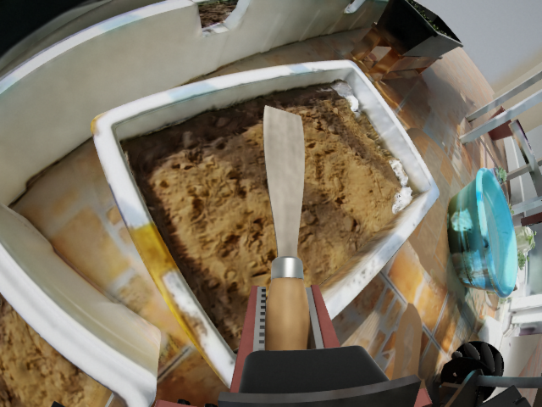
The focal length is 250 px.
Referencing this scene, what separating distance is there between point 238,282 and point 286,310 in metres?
0.129

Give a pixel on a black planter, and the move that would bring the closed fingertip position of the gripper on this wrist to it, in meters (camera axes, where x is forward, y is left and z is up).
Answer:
(435,40), offset (0.305, -0.404, 0.457)

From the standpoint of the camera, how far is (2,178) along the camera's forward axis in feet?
0.544

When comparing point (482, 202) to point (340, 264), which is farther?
point (482, 202)

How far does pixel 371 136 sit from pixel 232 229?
277 mm

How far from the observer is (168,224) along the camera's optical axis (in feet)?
0.709

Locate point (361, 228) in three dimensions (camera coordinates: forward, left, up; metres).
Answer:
(0.277, -0.106, -0.029)

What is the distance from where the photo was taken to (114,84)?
0.780ft

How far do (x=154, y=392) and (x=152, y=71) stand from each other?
13.67 inches

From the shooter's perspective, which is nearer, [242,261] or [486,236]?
[242,261]

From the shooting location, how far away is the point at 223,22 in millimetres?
310

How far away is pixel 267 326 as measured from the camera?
0.304ft

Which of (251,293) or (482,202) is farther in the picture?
(482,202)

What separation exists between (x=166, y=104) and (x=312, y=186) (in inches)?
6.89

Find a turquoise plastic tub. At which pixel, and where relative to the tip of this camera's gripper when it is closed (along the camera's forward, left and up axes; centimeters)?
[476, 225], offset (30.7, -46.2, -0.2)

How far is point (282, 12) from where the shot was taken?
0.356 m

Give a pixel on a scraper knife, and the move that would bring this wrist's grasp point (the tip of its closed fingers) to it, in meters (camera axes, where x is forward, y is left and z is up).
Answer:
[290, 332], offset (-0.031, -0.001, -0.002)

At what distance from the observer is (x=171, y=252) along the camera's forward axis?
20.3cm

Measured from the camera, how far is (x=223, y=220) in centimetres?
22.6

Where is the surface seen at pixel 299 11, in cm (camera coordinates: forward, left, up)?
(38.6, -5.6, 38.1)
